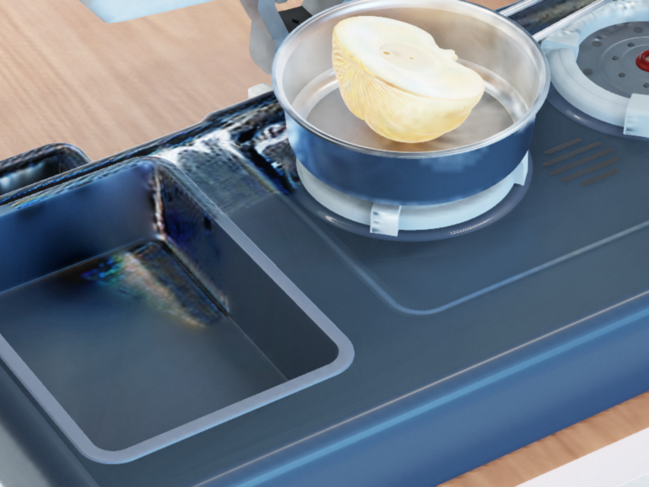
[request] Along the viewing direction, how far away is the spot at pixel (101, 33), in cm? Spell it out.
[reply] one hundred fourteen centimetres
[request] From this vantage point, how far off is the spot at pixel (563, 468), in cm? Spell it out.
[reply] ninety-four centimetres
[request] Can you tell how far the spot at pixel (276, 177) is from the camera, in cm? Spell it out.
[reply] one hundred centimetres
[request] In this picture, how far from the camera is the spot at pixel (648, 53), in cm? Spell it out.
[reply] one hundred five centimetres
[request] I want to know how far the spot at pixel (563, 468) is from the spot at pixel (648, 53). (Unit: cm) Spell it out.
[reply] nineteen centimetres
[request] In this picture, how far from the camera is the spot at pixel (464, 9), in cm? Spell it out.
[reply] one hundred one centimetres
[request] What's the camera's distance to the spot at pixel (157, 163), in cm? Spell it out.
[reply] one hundred centimetres
